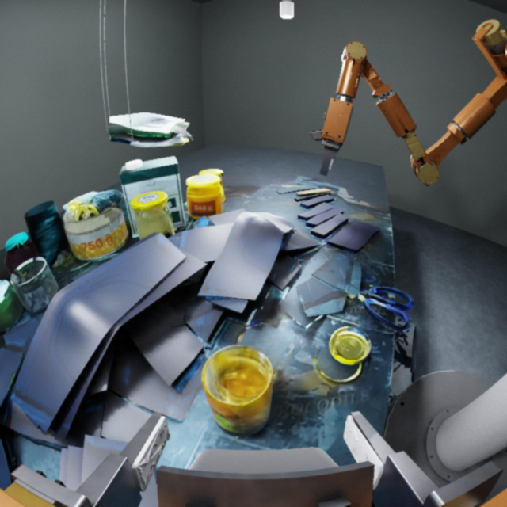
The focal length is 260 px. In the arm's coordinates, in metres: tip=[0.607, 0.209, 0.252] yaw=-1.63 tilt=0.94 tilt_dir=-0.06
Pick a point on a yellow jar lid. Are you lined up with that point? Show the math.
Yellow jar lid: pixel (352, 338)
Going straight down, the gripper lands at: (254, 472)
Offset right in the image ≈ 0.138 m
Offset up in the image ≈ 0.170 m
Image right, in the arm's axes = (cos(yaw), sin(yaw)) = (cos(-1.63), sin(-1.63)) = (-0.059, -0.998)
Image up, in the arm's axes = (-sin(yaw), cos(yaw)) = (0.998, -0.059)
Move = offset right × image right + offset up × image up = 0.138 × (-0.059, -0.998) + 0.170 × (0.998, -0.059) = (0.162, -0.148) m
Goal = tip + move = (0.607, 0.209) + (0.162, -0.148) = (0.769, 0.061) m
Distance to move = √(0.162² + (-0.148)²) = 0.219 m
Lined up (within 0.02 m)? 0.219 ≥ 0.02, so no
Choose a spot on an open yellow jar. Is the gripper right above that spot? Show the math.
Open yellow jar: pixel (248, 386)
Going straight down, the gripper lands at: (254, 472)
Offset right in the image ≈ -0.007 m
Offset up in the image ≈ 0.078 m
Image right, in the arm's axes = (cos(yaw), sin(yaw)) = (cos(-1.63), sin(-1.63)) = (-0.059, -0.998)
Image up, in the arm's axes = (-sin(yaw), cos(yaw)) = (0.998, -0.059)
Move = offset right × image right + offset up × image up = -0.007 × (-0.059, -0.998) + 0.078 × (0.998, -0.059) = (0.078, 0.002) m
Goal = tip + move = (0.607, 0.209) + (0.078, 0.002) = (0.685, 0.211) m
Distance to move = √(0.078² + 0.002²) = 0.078 m
Lined up (within 0.02 m)? 0.078 ≥ 0.02, so no
